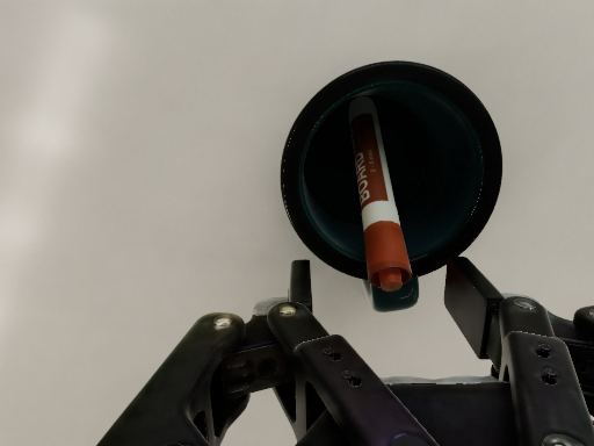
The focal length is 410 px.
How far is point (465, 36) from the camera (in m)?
0.265
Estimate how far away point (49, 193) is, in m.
0.294
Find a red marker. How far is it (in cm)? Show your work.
Position in the image: (369, 187)
Edges: (355, 164), (386, 159)
Apparent size = sqrt((386 - 355)^2 + (164 - 159)^2) = 31 px
True size: about 1.7 cm
Depth = focal length * true size / apparent size = 410 * 1.7 / 31 = 22.5 cm
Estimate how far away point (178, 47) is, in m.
0.269
